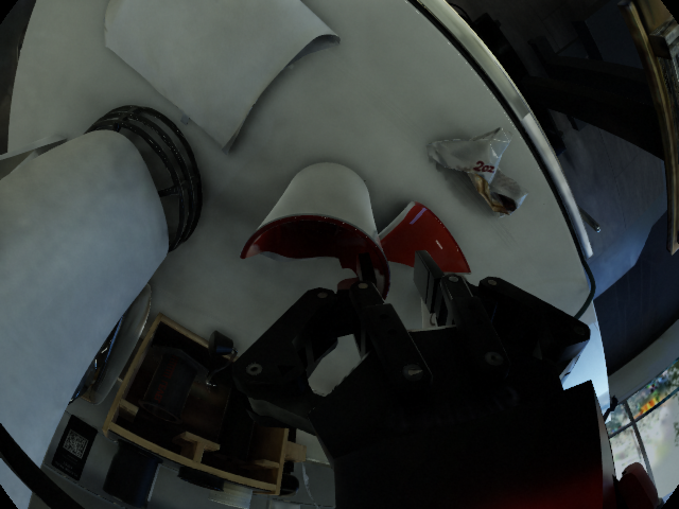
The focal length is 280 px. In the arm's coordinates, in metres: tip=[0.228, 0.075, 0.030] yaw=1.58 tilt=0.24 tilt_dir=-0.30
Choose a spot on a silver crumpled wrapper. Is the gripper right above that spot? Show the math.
Silver crumpled wrapper: at (482, 164)
Where the gripper would land: (378, 200)
Gap right in the picture: about 0.072 m
Gap up in the picture: about 0.050 m
Picture right, in the arm's axes = (cos(yaw), sin(yaw)) = (cos(1.58), sin(1.58)) = (-0.009, 1.000)
Picture up, in the arm's axes = (-sin(yaw), cos(yaw)) = (-1.000, -0.009)
Move = gap right * picture right + gap up * picture up = 0.072 * (-0.009, 1.000) + 0.050 * (-1.000, -0.009) = (-0.051, 0.072) m
New position = tip + move = (0.228, 0.075) + (-0.051, 0.072) = (0.177, 0.147) m
Length of the move = sqrt((-0.051)^2 + 0.072^2) = 0.088 m
Lined up (within 0.02 m)? 0.088 >= 0.02, so no
